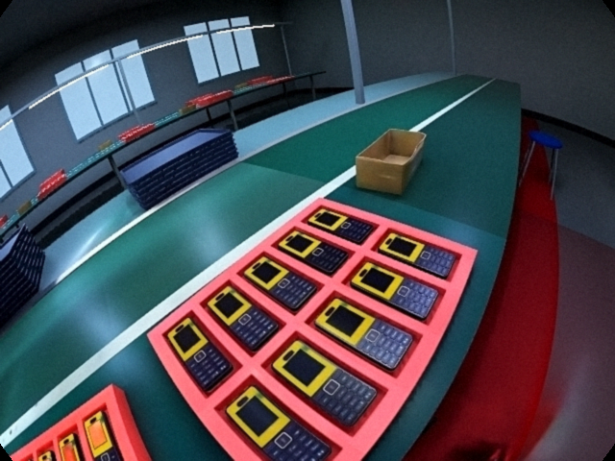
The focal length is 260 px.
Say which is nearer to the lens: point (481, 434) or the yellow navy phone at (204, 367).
the yellow navy phone at (204, 367)
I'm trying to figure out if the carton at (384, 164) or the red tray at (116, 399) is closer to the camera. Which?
the red tray
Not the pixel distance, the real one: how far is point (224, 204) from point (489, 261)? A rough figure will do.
24 inches
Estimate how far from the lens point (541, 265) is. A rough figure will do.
40 inches
